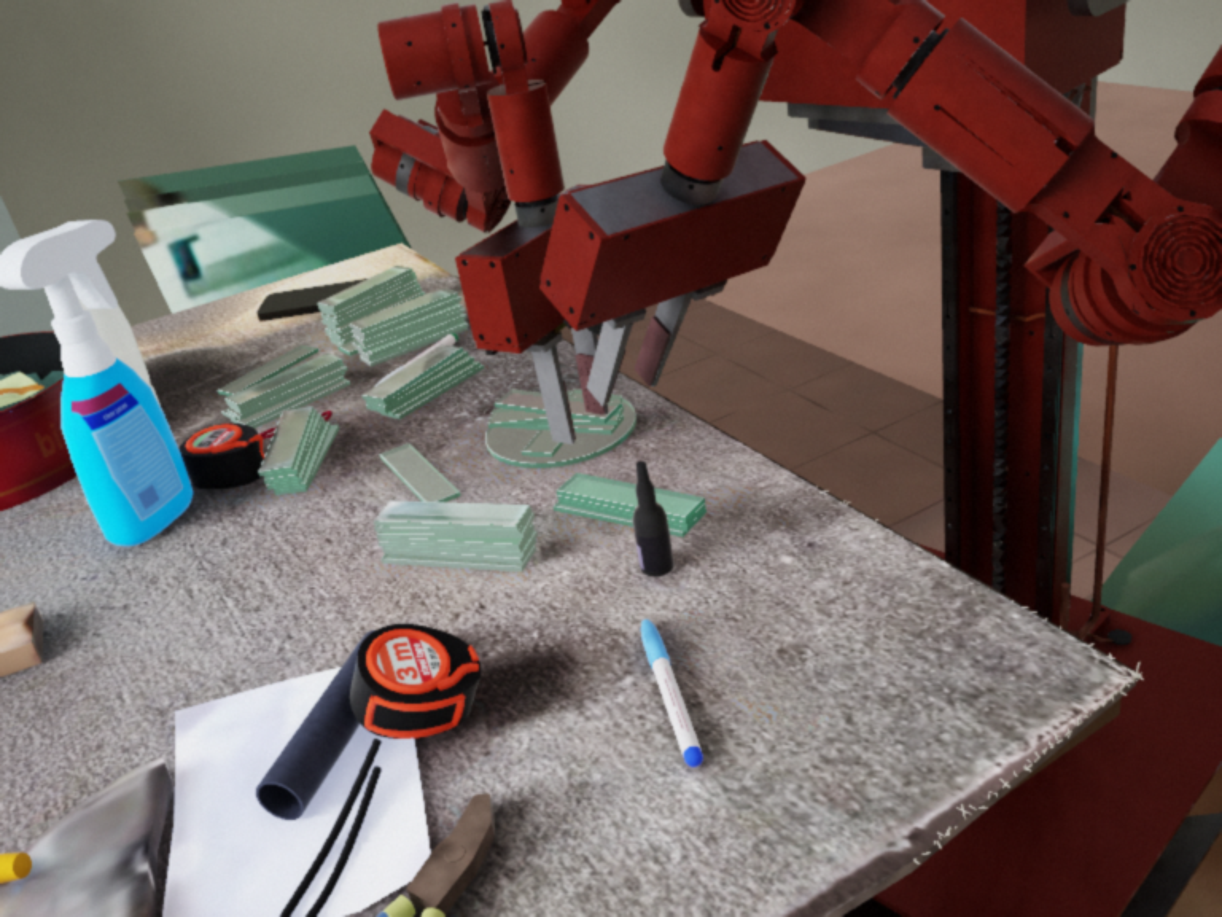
The real-world length of the blue spray bottle near <112, 424> comes to approximately 14.9 centimeters.
Measured across, the blue spray bottle near <112, 424> comes to 8.7 centimeters.
Going straight from the white marker near <681, 717> to the blue handled pliers near <424, 892> covers 18.0 centimeters.
Of the blue spray bottle near <112, 424> and the tape measure near <419, 701>, the one in front from the camera's view is the tape measure.
The real-world width of the tape measure near <419, 701> is close to 7.4 centimeters.
